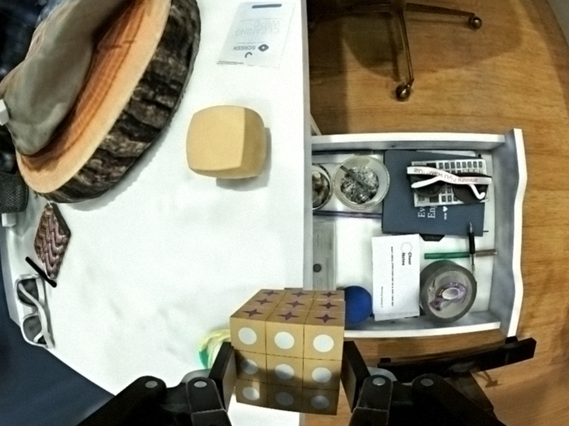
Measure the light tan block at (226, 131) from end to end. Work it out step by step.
True span ~ 5.5 cm
Edge pixels: (226, 105), (226, 178)
Span in pixels = 178 - 105 = 73 px
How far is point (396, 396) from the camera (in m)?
0.084
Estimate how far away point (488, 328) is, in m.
0.339
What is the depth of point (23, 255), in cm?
37.0
